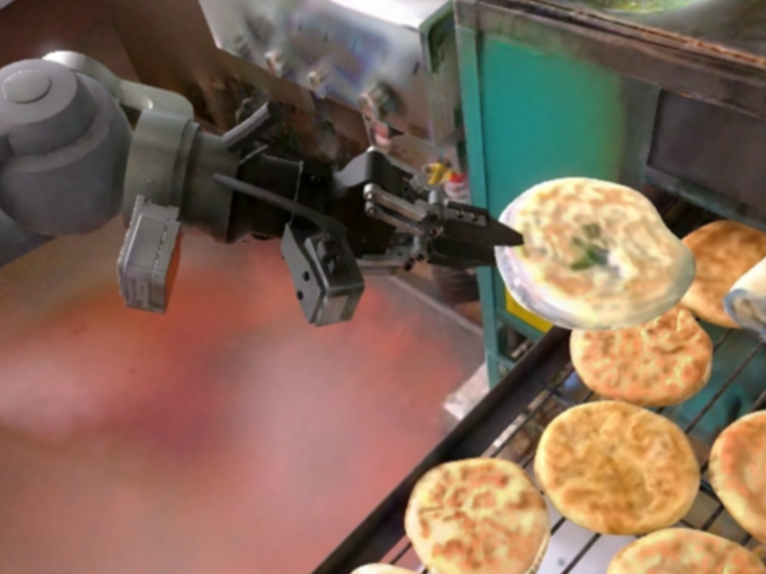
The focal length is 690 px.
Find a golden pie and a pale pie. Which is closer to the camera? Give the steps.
Golden pie: pixel (616, 476), depth: about 55.1 cm
Pale pie: pixel (625, 282), depth: about 43.1 cm
Comparison: 43.1 < 55.1
Answer: pale pie
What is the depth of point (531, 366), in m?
0.647
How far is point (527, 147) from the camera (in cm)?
72.7
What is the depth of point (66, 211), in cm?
39.6
